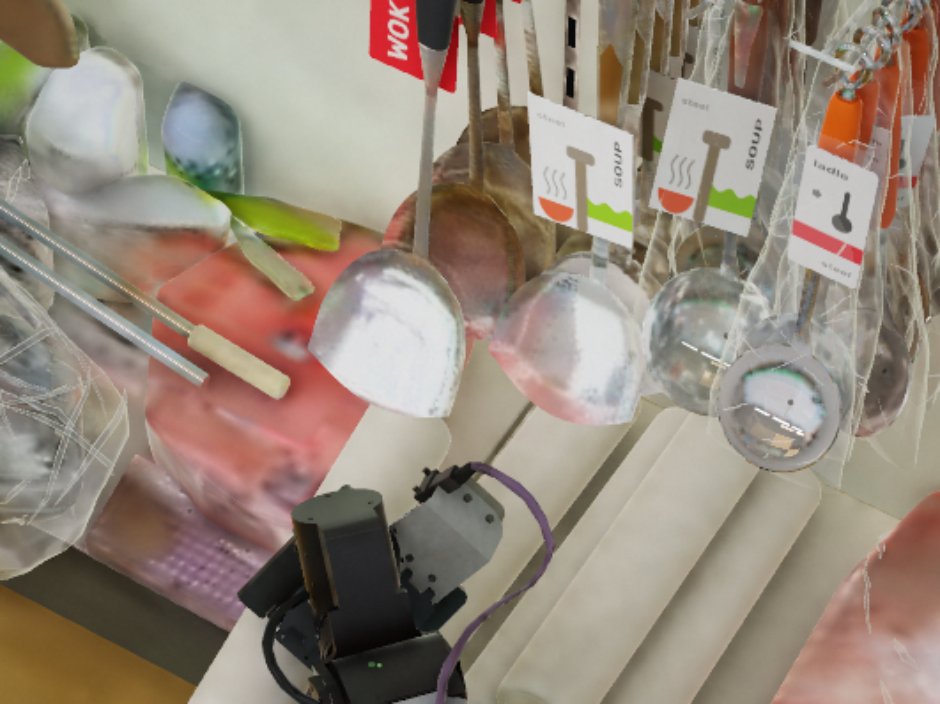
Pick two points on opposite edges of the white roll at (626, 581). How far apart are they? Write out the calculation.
Physical span ~ 6.2 cm
Opposite edges: (589, 556), (664, 608)
Span in pixels = sqrt((664 - 589)**2 + (608 - 556)**2) = 91 px
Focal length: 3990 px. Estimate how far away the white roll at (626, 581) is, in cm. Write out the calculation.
Distance from the camera = focal length * physical span / span in pixels = 3990 * 6.2 / 91 = 271.8 cm
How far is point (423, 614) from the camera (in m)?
2.527
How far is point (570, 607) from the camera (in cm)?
266.4
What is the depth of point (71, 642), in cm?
290.2
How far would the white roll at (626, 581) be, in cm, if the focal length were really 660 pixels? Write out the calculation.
Distance from the camera = focal length * physical span / span in pixels = 660 * 6.2 / 91 = 45.0 cm
